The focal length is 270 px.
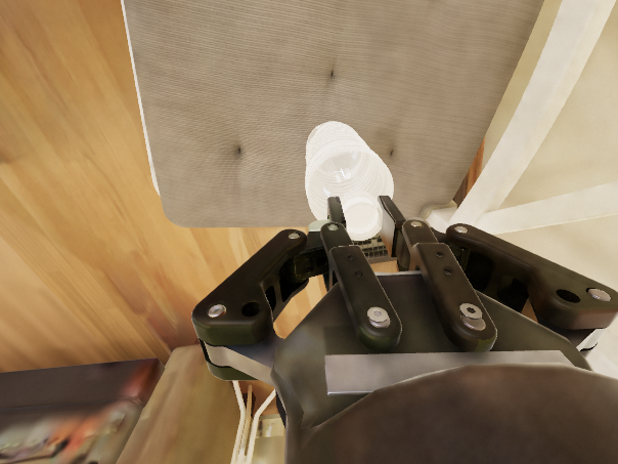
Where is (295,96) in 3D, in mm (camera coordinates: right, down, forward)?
(-14, -151, 297)

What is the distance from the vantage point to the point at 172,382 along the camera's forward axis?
0.986 meters

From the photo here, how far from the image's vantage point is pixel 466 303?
0.244ft

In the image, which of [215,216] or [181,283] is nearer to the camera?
[215,216]

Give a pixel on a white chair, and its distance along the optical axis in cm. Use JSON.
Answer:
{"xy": [570, 43], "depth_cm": 21.9}

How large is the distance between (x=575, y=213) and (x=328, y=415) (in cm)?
28.4

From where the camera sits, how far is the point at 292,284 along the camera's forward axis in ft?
0.410

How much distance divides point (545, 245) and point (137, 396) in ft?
4.099

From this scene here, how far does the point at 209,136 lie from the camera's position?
322 mm

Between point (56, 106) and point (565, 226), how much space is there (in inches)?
50.96

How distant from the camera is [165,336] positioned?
126.4 cm

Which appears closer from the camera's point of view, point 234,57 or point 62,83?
point 234,57

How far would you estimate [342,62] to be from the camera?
0.281 meters

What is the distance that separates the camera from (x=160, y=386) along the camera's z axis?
98.3cm

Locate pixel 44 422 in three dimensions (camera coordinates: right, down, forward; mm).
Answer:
(-816, 587, 873)

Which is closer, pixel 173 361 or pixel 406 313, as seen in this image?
pixel 406 313

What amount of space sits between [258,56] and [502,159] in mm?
280

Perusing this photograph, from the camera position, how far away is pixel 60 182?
0.888m
